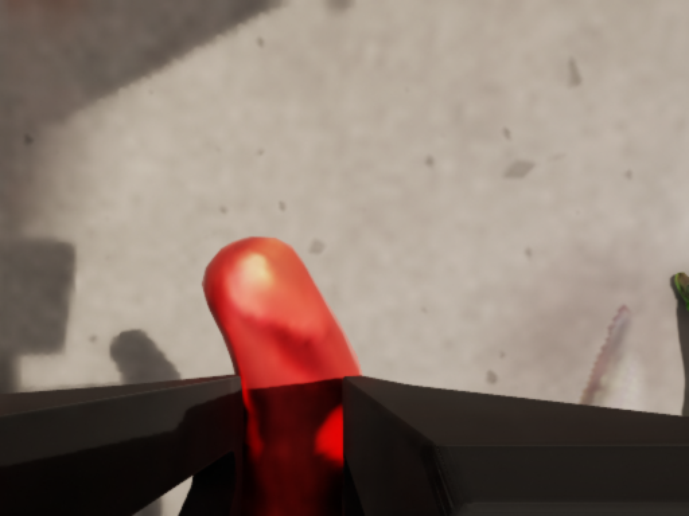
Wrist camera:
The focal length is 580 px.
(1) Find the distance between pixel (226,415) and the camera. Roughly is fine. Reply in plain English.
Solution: The distance from the camera to pixel (226,415) is 3 inches.
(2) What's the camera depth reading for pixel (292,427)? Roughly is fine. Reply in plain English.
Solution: Looking through the camera, pixel (292,427) is about 3 inches away.
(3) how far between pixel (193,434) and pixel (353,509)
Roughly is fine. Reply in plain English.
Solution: A straight line from pixel (193,434) to pixel (353,509) would be 1 inch long.
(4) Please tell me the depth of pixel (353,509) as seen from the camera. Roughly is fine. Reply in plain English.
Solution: From the lens, pixel (353,509) is about 3 inches away.
